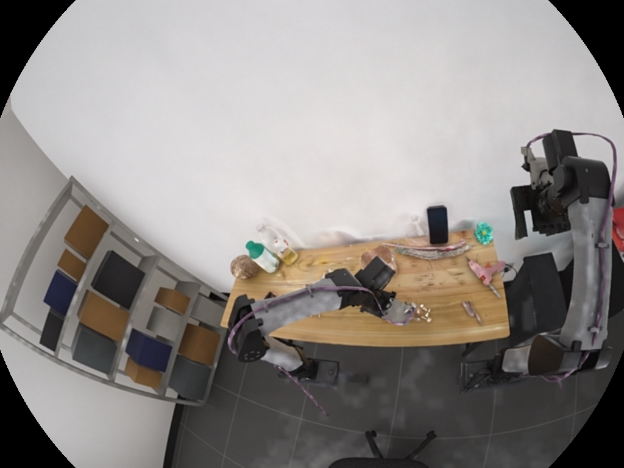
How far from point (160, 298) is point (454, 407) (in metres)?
2.206

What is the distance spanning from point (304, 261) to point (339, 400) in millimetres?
970

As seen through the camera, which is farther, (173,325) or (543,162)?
(173,325)

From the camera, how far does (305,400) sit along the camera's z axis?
126.3 cm

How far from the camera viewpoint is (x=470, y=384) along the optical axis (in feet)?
1.426

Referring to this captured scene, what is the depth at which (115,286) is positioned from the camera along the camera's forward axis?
3.654ft

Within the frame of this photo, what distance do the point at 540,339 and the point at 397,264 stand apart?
0.618 meters

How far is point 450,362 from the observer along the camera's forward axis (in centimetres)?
102.3

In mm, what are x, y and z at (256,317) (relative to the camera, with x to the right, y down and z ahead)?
(-102, 155, 398)

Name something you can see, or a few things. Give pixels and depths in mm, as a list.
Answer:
- pink glue gun [487,270]: 591 mm
- black phone [442,237]: 739 mm
- clear plastic bottle [412,230]: 753 mm
- silver glitter tinsel strands [437,255]: 727 mm

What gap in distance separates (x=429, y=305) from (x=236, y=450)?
71.27 inches

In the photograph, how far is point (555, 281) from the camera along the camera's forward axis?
0.620m

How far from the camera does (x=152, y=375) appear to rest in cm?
117.7

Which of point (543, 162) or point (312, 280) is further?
point (312, 280)

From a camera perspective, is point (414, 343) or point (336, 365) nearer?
point (414, 343)

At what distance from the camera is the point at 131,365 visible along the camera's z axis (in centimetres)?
114.5

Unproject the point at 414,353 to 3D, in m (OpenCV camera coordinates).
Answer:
(0.622, 0.726, 1.163)

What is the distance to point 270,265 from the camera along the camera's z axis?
1.036 m
